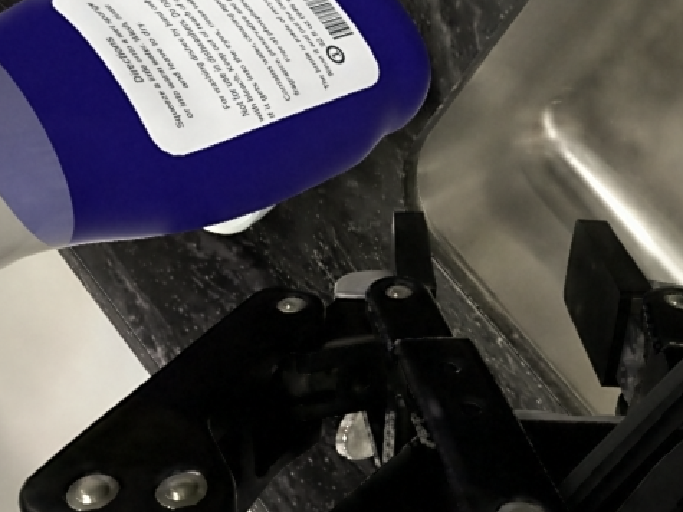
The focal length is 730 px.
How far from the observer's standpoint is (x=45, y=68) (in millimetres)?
220

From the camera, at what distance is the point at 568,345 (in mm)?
385

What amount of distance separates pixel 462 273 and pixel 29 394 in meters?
0.237

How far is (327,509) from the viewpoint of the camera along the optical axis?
404 mm

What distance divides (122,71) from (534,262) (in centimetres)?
25.7

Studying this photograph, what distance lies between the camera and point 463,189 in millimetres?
408

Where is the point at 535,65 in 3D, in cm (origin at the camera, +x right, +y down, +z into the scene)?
(10.6, -10.4, 39.8)

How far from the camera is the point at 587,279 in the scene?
15.6 centimetres

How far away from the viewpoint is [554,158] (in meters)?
0.453

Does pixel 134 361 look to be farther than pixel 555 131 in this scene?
No

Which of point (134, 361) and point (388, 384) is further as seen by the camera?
point (134, 361)

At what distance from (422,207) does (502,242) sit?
55mm

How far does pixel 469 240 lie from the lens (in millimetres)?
397

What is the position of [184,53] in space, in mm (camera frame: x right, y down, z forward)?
(-53, -69, 252)

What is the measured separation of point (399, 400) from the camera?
0.343ft

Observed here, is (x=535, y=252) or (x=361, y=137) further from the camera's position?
(x=535, y=252)

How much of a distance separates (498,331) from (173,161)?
0.200 metres
